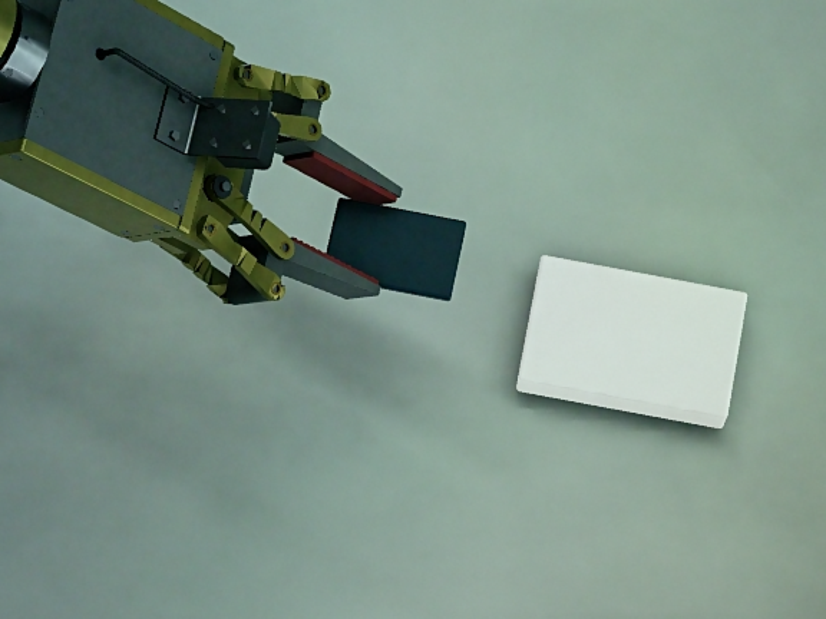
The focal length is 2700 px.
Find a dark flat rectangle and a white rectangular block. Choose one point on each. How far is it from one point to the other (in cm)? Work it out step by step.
Dark flat rectangle: pixel (422, 271), depth ≈ 127.4 cm
White rectangular block: pixel (661, 353), depth ≈ 134.1 cm
Difference across the image ≈ 12.2 cm
Depth difference = 134.1 − 127.4 = 6.7 cm
Distance = √(difference across the image² + depth difference²) = √(12.2² + 6.7²) = 13.9 cm
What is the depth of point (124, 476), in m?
1.333
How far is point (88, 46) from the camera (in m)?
1.136
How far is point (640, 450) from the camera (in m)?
1.351
